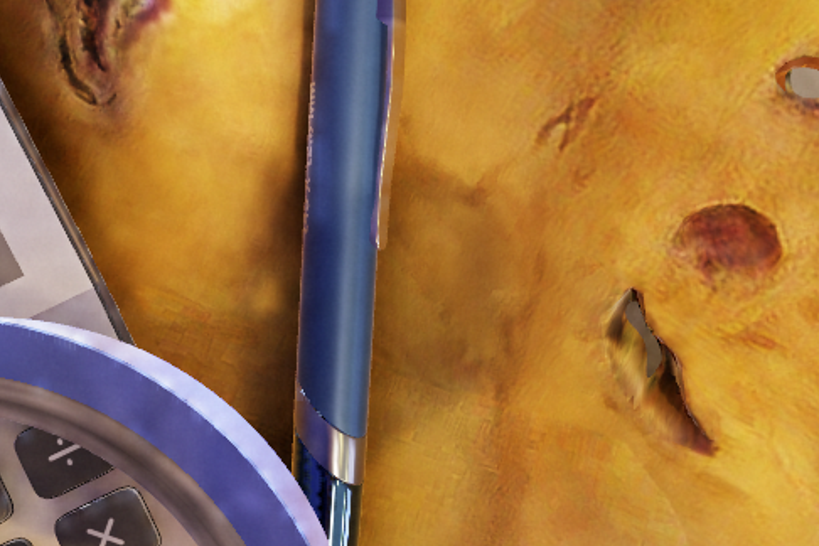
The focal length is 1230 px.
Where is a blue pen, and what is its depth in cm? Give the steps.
Location: (337, 321)
Edge pixels: (305, 198), (388, 203)
Apparent size = sqrt((388 - 305)^2 + (203 - 198)^2) = 83 px
True size: about 1.3 cm
Depth = focal length * true size / apparent size = 1230 * 1.3 / 83 = 19.3 cm
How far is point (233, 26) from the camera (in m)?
0.187
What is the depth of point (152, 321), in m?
0.204
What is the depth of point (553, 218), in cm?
18.6
